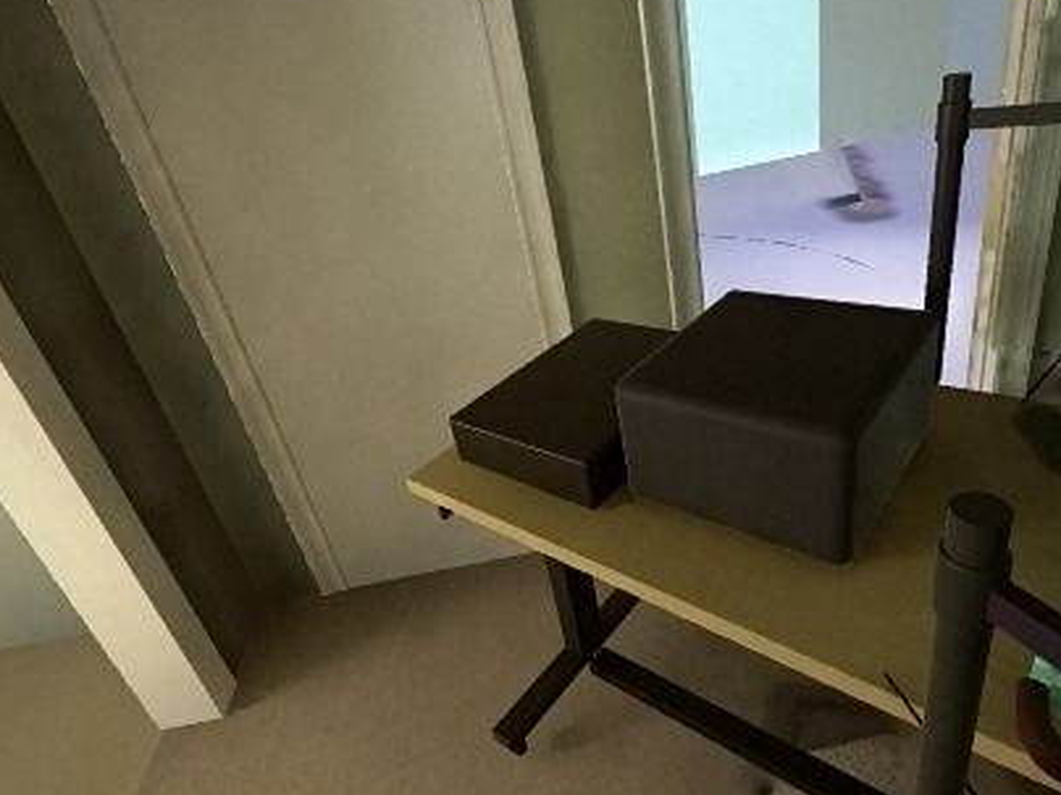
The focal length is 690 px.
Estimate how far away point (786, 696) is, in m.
1.596
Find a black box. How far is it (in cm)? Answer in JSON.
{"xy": [720, 397], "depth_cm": 84.6}
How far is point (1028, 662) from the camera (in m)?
0.687
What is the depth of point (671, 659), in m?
1.743
